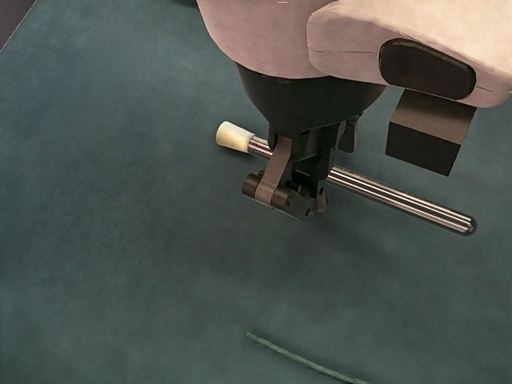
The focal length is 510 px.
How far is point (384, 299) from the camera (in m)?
0.336
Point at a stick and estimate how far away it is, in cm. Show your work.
Location: (411, 201)
Edge pixels: (398, 211), (406, 191)
Span in the image = √((406 - 398)² + (211 - 191)²) = 22 px
Real span ≈ 1.5 cm
Depth = focal length · real span / span in the image = 510 · 1.5 / 22 = 34.8 cm
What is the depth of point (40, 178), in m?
0.428
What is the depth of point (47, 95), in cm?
46.4
